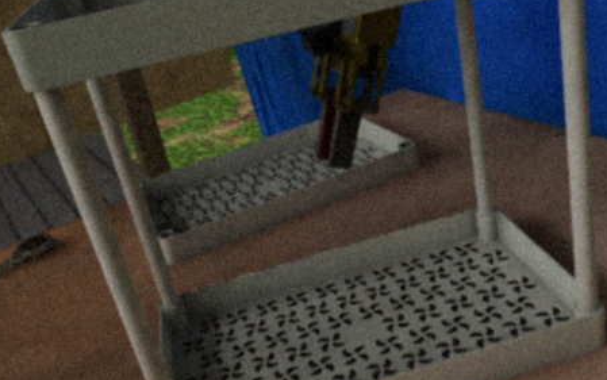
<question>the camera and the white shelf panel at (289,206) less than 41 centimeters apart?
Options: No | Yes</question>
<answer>No</answer>
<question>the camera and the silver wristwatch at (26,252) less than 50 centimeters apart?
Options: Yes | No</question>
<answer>No</answer>
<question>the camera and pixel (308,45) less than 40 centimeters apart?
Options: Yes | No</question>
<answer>No</answer>
